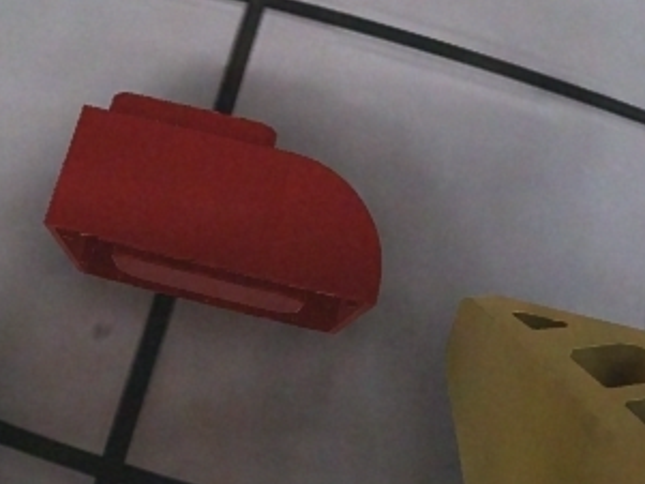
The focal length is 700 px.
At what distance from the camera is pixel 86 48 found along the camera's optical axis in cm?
13.3

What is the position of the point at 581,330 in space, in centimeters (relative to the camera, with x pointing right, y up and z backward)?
(3.3, -1.1, -8.3)

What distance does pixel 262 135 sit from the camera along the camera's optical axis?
10.3 cm

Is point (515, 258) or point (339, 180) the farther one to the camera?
point (515, 258)

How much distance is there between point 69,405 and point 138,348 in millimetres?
16

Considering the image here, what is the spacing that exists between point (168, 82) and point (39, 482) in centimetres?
8.1

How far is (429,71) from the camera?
144mm

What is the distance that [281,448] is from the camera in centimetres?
11.9

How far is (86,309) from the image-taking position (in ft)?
0.392

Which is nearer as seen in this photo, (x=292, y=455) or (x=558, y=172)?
(x=292, y=455)

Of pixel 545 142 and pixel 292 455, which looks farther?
pixel 545 142

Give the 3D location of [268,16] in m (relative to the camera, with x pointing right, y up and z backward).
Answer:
(-0.011, 0.048, -0.142)

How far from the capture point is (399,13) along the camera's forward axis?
14.7 cm

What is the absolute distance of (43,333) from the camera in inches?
4.61

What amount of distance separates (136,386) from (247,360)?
0.066 ft

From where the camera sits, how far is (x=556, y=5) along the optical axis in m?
0.156

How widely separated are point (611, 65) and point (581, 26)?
0.012m
